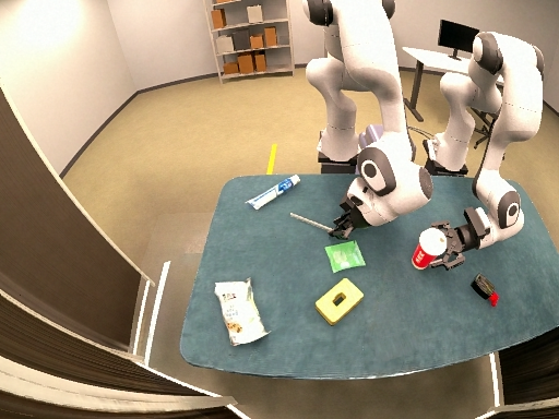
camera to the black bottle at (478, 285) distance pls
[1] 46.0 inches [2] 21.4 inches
[2] 21.4 inches
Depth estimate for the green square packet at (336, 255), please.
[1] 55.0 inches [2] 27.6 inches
[2] 27.6 inches
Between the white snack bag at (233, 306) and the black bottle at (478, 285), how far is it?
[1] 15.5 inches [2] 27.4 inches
[2] 27.4 inches
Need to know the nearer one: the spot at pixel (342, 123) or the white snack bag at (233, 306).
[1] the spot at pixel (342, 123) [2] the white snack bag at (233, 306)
[2] the white snack bag at (233, 306)
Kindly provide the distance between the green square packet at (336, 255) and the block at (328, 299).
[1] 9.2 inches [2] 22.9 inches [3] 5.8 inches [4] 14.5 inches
[3] 5.8 inches
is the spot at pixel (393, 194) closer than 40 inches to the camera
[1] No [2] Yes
[2] Yes
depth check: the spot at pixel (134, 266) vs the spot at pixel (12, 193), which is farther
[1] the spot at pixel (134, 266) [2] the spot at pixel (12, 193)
[1] the spot at pixel (134, 266)
